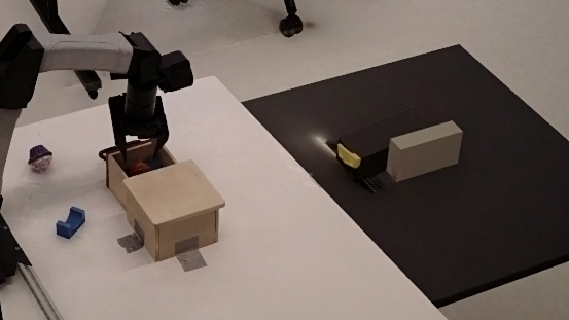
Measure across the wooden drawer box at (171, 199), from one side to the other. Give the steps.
Real span ≈ 15.4 cm
Edge pixels: (161, 167), (185, 239)
Span in the image = √((185 - 161)² + (239 - 167)²) = 76 px
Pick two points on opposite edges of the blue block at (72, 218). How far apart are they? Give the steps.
Real span ≈ 6.8 cm
Edge pixels: (58, 235), (82, 209)
Span in the image = √((82 - 58)² + (235 - 209)²) = 35 px
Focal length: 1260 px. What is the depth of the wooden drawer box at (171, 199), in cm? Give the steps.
Depth = focal length × real span / span in the image = 1260 × 15.4 / 76 = 255.3 cm
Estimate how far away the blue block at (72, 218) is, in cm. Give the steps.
Depth = focal length × real span / span in the image = 1260 × 6.8 / 35 = 244.8 cm
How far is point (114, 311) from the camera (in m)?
2.282
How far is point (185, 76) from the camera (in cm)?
234.6
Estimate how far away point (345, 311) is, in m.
2.302
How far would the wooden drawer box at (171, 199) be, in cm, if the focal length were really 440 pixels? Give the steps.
Depth = focal length × real span / span in the image = 440 × 15.4 / 76 = 89.2 cm
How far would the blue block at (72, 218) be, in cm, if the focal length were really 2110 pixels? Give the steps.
Depth = focal length × real span / span in the image = 2110 × 6.8 / 35 = 409.9 cm
